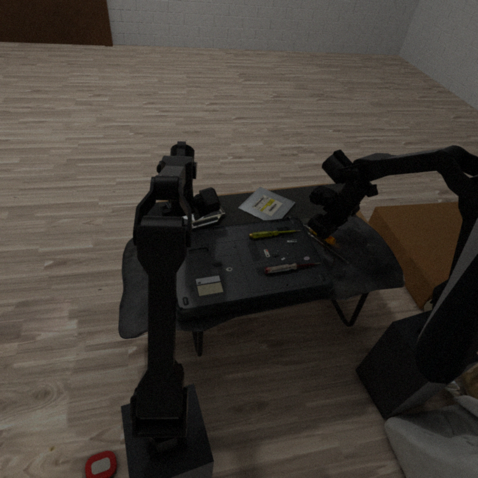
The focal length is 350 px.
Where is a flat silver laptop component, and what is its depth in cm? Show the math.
Position in the image: (275, 208)
Edges: (248, 197), (285, 214)
Size in the image = sqrt((285 - 248)^2 + (214 - 197)^2) = 41 px
True size ≈ 12.9 cm
Depth = focal length * true size / size in the image = 350 * 12.9 / 41 = 110.1 cm
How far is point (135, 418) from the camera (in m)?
0.55
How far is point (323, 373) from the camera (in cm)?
101.9
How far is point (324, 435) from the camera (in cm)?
90.2
